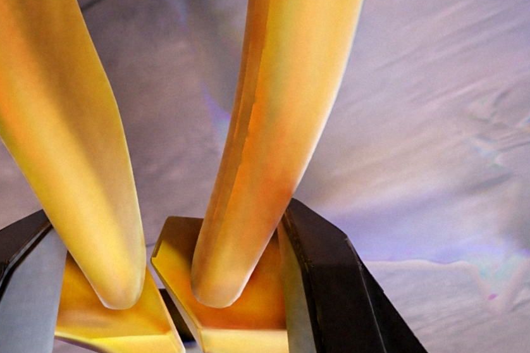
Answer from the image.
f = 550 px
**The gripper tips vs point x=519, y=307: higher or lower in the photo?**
higher

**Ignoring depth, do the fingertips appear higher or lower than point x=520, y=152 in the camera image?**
lower

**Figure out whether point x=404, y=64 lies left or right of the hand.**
right

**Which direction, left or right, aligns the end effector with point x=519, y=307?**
right

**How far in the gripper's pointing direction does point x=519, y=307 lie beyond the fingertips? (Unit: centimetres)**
6.4 centimetres

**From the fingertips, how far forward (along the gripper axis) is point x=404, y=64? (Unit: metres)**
0.053 metres

